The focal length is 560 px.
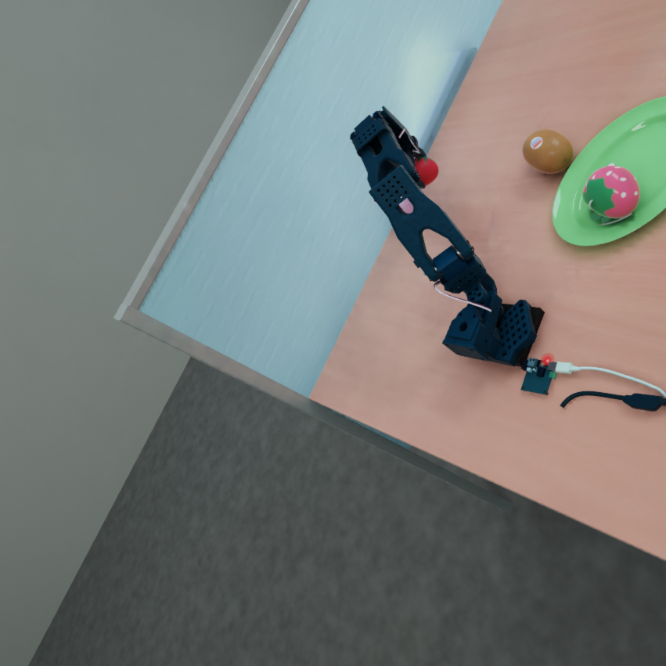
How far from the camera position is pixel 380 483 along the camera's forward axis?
174.3cm

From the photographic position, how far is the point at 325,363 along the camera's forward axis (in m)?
0.98

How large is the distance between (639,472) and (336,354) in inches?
19.97

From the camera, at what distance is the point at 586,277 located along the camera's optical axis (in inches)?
27.95

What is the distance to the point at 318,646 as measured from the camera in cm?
164.3

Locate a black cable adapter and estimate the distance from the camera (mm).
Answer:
[642,403], 590 mm

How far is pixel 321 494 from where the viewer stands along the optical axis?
1891 millimetres

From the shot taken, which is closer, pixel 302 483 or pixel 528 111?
pixel 528 111

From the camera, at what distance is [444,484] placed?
1.59m

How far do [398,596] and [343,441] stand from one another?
1.761 feet

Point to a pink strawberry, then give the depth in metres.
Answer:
(612,199), 0.675 metres

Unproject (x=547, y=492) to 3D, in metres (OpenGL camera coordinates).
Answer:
(0.236, -0.176, -0.629)

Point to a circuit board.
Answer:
(538, 368)

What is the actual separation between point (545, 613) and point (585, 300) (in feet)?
2.95

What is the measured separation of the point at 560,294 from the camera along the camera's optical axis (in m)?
0.72

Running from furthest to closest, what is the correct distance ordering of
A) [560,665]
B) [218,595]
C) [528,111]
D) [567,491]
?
1. [218,595]
2. [560,665]
3. [528,111]
4. [567,491]

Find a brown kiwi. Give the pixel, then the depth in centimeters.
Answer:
(553, 156), 77.4 centimeters

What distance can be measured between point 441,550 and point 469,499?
0.504ft

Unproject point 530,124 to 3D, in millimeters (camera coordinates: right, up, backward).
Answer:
(314, 334, -895)

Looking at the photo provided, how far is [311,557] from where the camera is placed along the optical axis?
1.80 m
